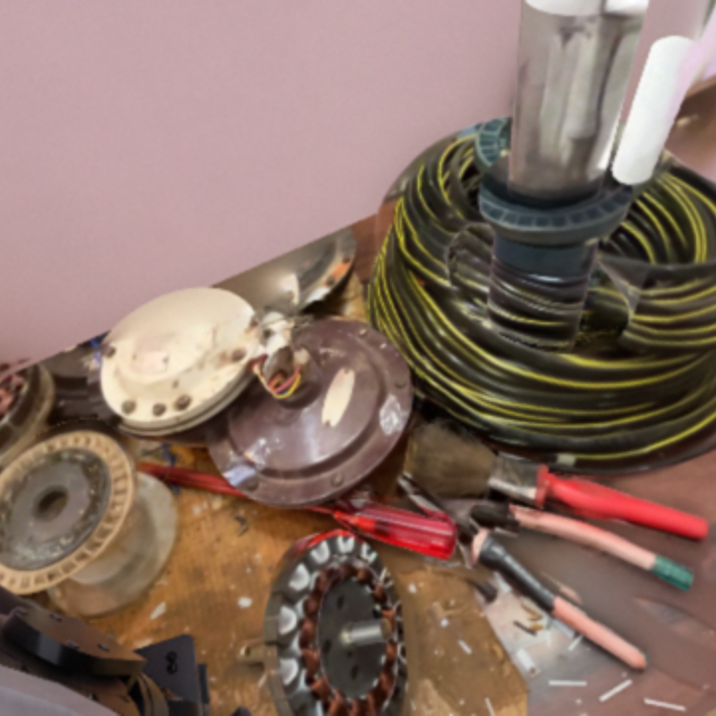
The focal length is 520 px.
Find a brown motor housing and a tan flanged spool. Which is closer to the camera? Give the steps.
Brown motor housing: pixel (329, 378), depth: about 44.4 cm
Tan flanged spool: pixel (78, 518), depth: about 38.6 cm
Depths: 38.6 < 44.4
Closer: tan flanged spool
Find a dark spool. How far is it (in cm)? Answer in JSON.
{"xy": [553, 241], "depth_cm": 35.5}
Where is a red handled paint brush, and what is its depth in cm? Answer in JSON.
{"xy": [472, 472], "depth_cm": 41.8}
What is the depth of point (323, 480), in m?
0.410
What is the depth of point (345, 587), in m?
0.354
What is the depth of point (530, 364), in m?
0.421
